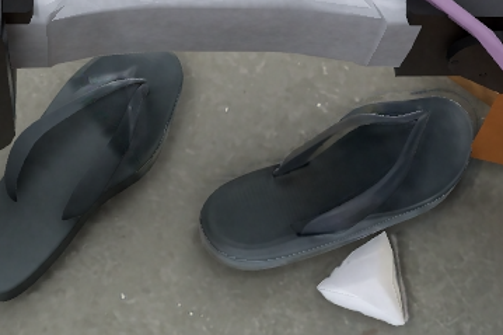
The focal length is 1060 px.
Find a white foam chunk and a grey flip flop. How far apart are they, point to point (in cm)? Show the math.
White foam chunk: at (346, 288), depth ~ 80.5 cm
Grey flip flop: at (425, 147), depth ~ 87.5 cm
Gap in the image plane ~ 12.2 cm
Depth gap = 87.5 - 80.5 = 7.0 cm
Distance = sqrt(gap in the image plane**2 + depth gap**2) = sqrt(12.2**2 + 7.0**2) = 14.1 cm
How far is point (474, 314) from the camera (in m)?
0.840
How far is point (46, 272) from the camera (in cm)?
81.6
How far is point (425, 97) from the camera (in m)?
0.899
